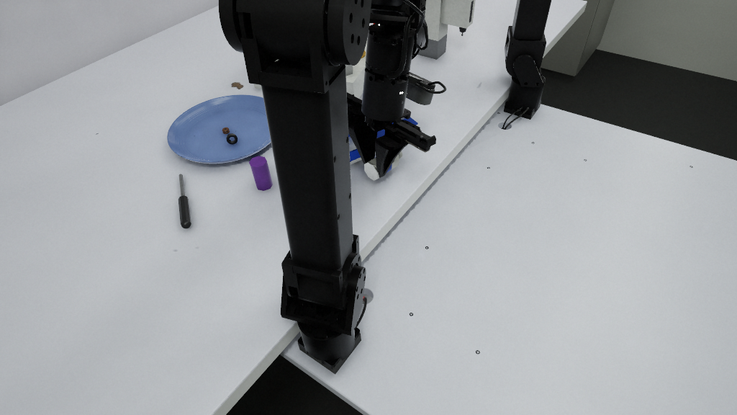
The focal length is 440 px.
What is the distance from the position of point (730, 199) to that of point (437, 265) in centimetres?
47.4

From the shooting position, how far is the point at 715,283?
580mm

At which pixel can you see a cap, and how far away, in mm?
(258, 166), 634 mm

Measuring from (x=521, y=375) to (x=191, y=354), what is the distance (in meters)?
0.370

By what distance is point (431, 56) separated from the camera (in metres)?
0.931

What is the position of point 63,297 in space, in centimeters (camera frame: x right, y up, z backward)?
(-37.5, -11.0, -54.7)

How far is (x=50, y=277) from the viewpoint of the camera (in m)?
0.570

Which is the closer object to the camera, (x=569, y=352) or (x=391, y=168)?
(x=569, y=352)

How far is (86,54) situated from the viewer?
0.972m

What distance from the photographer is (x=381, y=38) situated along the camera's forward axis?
1.673ft

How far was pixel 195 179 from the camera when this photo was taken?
692 millimetres

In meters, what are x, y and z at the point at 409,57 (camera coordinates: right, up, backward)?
(0.050, 0.183, -0.540)

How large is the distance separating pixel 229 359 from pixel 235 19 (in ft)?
1.144

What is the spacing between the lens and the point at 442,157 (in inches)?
27.73

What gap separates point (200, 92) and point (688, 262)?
0.868 meters

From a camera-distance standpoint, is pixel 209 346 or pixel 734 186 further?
pixel 734 186

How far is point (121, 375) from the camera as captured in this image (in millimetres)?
472

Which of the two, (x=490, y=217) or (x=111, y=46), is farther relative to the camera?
(x=111, y=46)
